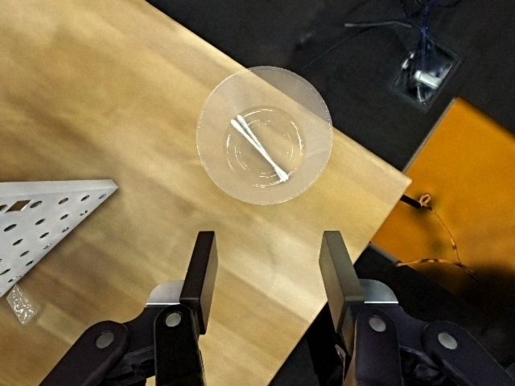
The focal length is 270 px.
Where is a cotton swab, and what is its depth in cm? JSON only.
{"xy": [285, 176], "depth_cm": 25.8}
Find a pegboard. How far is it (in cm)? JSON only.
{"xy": [22, 256], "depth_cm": 24.5}
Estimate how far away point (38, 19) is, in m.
0.27
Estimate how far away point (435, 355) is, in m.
0.08
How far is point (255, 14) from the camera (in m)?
0.97
